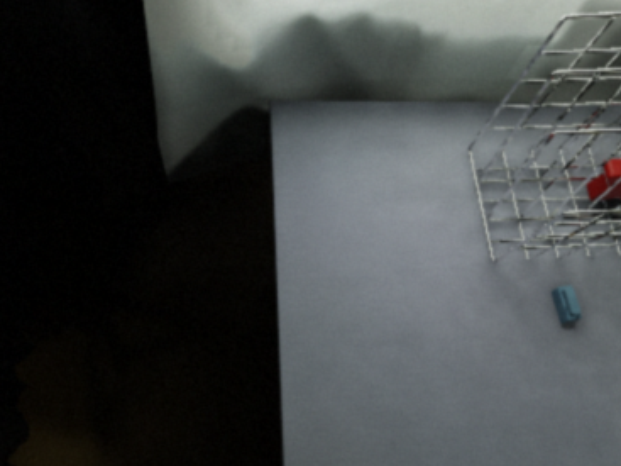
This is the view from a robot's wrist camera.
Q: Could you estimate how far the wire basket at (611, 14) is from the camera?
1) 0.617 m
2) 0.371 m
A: 2)
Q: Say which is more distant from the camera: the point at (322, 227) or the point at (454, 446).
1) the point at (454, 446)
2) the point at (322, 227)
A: 2)
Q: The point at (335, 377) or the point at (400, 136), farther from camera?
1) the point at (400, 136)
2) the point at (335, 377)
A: 1)
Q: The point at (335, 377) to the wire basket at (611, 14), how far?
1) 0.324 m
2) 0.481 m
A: 1)
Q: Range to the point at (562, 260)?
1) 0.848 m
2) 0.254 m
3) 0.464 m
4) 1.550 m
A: 3)
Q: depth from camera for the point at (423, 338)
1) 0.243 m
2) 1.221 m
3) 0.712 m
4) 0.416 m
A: 4)
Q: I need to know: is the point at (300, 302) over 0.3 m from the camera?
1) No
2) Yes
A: 2)
